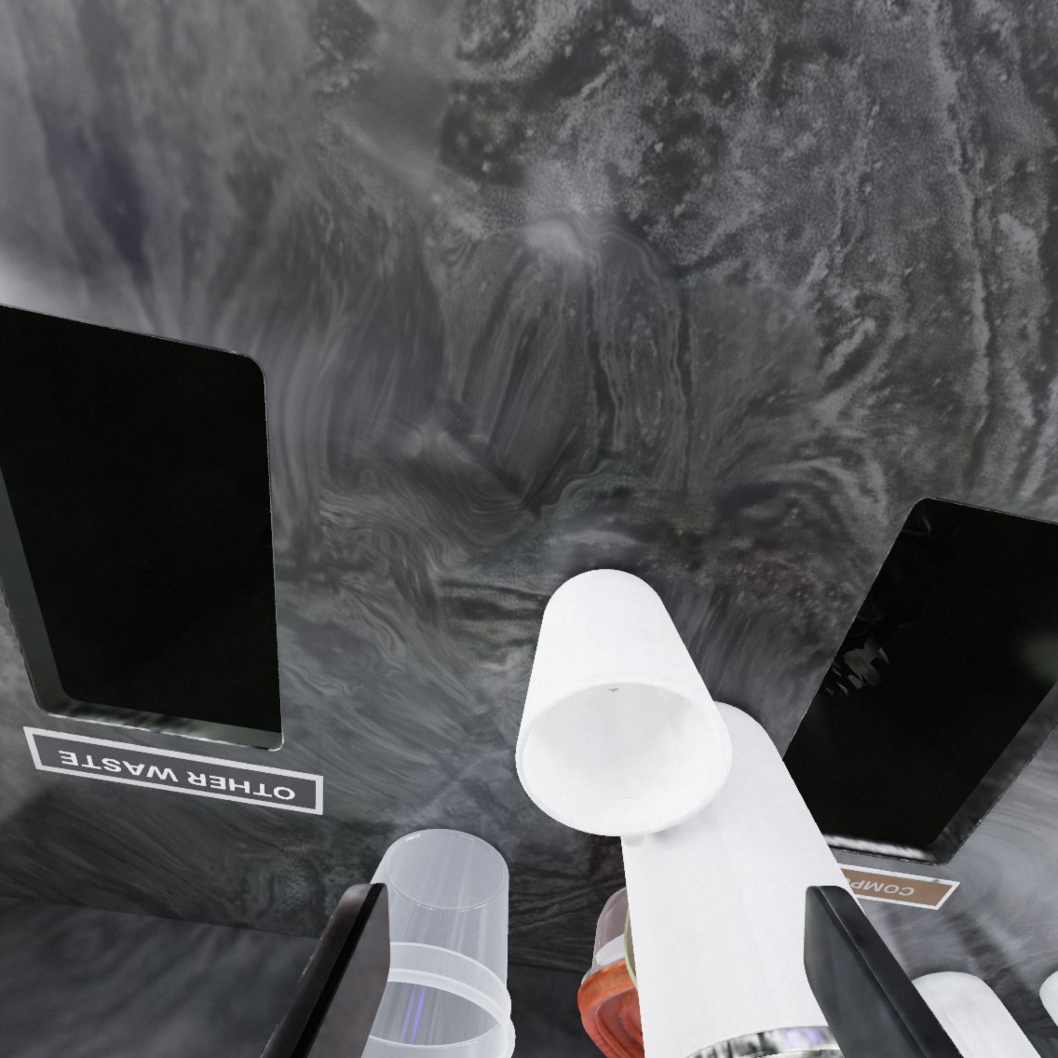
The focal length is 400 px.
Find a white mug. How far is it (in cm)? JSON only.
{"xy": [640, 713], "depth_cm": 18.8}
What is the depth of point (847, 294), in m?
0.161
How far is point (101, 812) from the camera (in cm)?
27.1
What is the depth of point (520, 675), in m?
0.227
